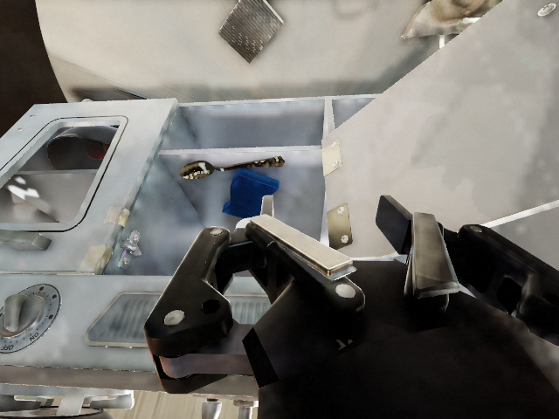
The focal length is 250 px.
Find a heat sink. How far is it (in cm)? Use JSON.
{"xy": [262, 23], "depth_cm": 36.1}
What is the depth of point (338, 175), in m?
0.27
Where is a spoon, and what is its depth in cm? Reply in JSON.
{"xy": [187, 171], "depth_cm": 36.1}
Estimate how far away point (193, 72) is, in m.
0.43
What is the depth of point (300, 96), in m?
0.47
